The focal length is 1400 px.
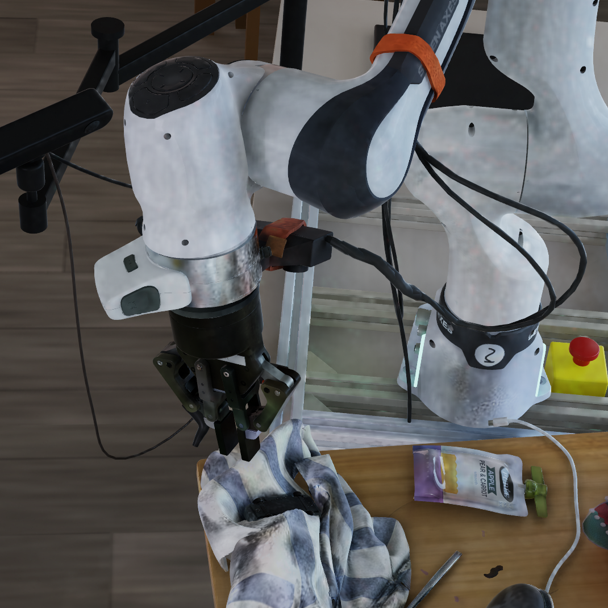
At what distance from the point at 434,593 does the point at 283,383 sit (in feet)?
0.848

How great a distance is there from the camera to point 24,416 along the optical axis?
8.748 feet

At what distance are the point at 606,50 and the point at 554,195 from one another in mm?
1106

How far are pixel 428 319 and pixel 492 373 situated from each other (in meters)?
0.136

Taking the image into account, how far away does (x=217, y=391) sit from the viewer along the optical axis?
1.174 meters

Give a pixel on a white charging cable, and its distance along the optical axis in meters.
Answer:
[505, 420], 1.411 meters

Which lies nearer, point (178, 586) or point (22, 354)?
point (178, 586)

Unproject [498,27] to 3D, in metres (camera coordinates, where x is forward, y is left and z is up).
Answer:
(1.394, -0.194, 0.276)

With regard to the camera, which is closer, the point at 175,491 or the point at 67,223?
the point at 67,223

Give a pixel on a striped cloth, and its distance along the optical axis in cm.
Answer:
(288, 550), 118.5 cm

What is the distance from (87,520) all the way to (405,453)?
1235 mm

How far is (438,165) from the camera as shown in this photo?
110.6 centimetres

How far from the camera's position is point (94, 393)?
272.7cm

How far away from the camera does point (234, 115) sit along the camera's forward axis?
1.032 meters

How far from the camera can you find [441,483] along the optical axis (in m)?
1.306

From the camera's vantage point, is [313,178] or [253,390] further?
[253,390]

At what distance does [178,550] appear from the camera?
2.444m

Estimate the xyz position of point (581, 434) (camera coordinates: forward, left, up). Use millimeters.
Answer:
(1409, -281, -133)

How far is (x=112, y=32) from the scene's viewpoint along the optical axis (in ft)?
5.226
